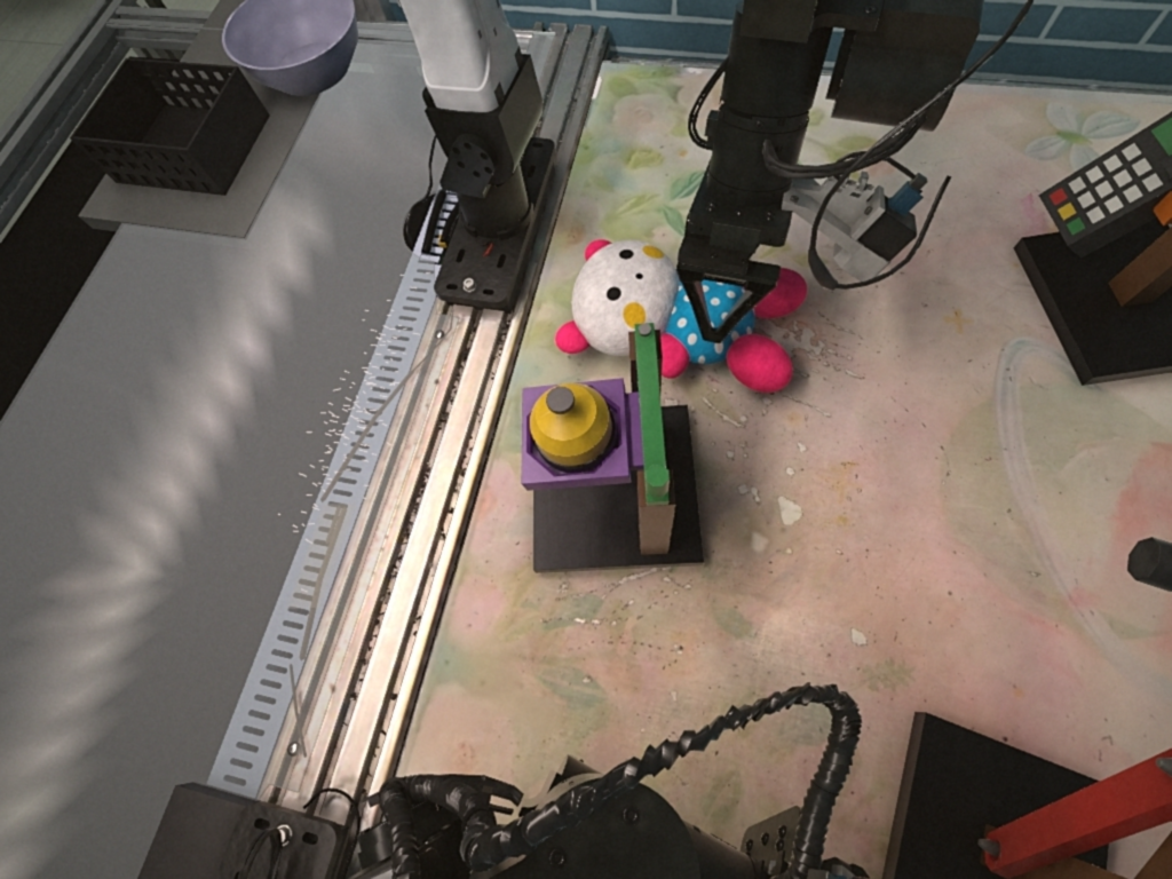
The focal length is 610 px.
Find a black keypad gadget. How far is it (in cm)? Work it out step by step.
Position in the image: (1099, 213)
Opposite edges: (1103, 153), (1146, 222)
Size in pixels = sqrt((1146 - 1103)^2 + (222 - 153)^2) = 81 px
True size: about 6.3 cm
Distance = focal length * true size / size in pixels = 610 * 6.3 / 81 = 47.4 cm
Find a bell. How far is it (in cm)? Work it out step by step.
Position in the image: (576, 427)
Opposite edges: (535, 446), (609, 409)
Size in pixels = sqrt((609 - 535)^2 + (446 - 409)^2) = 83 px
True size: about 5.0 cm
Distance = focal length * true size / size in pixels = 610 * 5.0 / 83 = 36.7 cm
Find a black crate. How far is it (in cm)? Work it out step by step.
Position in the image: (168, 142)
Opposite edges: (162, 188), (177, 61)
Size in pixels = sqrt((177 - 162)^2 + (188 - 61)^2) = 128 px
True size: about 13.6 cm
Distance = focal length * true size / size in pixels = 610 * 13.6 / 128 = 64.8 cm
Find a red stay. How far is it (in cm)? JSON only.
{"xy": [1114, 809], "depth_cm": 26.8}
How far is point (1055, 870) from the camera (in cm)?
30.4
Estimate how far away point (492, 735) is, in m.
0.432
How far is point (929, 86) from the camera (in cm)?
32.9
